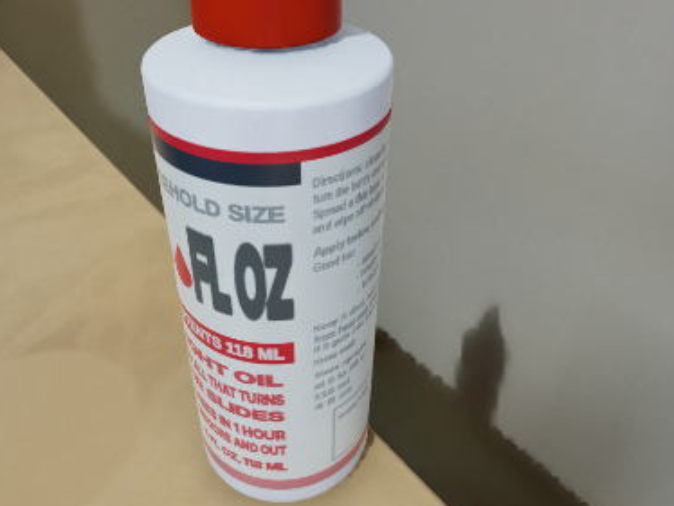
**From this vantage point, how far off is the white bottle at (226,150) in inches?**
3.4 inches

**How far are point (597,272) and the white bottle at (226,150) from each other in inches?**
18.3 inches

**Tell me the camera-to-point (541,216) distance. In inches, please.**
20.2 inches

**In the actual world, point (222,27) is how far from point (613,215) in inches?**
17.2 inches

